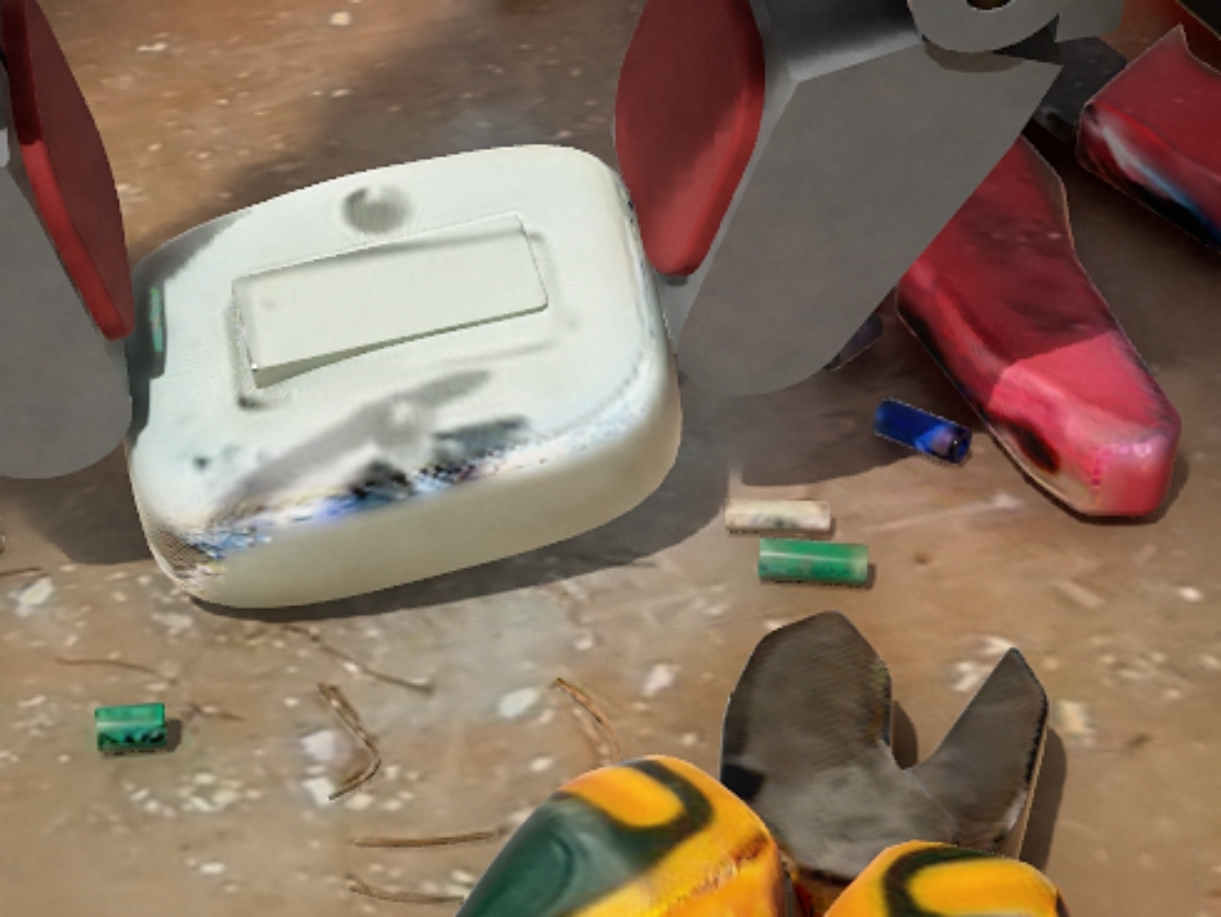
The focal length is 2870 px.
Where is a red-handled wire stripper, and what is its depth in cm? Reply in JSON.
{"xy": [1057, 372], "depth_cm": 33.0}
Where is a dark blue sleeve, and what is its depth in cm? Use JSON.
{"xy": [895, 427], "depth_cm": 33.9}
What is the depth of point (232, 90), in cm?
41.4
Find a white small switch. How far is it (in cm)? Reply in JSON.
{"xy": [432, 412], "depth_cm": 29.4}
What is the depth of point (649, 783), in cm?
26.2
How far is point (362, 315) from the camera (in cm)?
29.6
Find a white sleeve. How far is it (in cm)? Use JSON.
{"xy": [801, 512], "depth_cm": 32.6}
